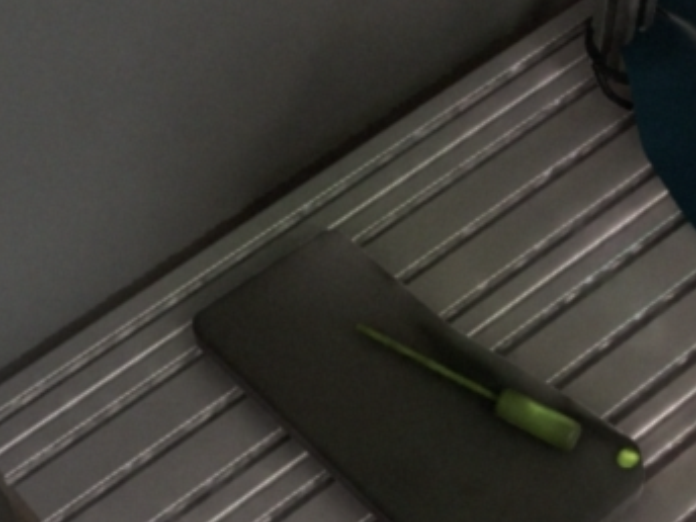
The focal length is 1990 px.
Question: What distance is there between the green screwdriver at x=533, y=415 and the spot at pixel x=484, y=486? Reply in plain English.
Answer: About 0.05 m.

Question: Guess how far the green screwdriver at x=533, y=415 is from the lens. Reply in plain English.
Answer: The camera is 1.17 m from the green screwdriver at x=533, y=415.

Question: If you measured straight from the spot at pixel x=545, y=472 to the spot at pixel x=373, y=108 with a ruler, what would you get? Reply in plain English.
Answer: Looks like 0.32 m.

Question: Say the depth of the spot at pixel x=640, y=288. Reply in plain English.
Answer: I'd say 1.26 m.

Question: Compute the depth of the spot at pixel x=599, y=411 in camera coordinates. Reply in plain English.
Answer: It's about 1.21 m away.

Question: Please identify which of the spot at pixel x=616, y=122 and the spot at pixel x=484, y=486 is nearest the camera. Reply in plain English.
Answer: Going with the spot at pixel x=484, y=486.

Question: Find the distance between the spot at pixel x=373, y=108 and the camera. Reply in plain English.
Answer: 1.36 m from the camera.

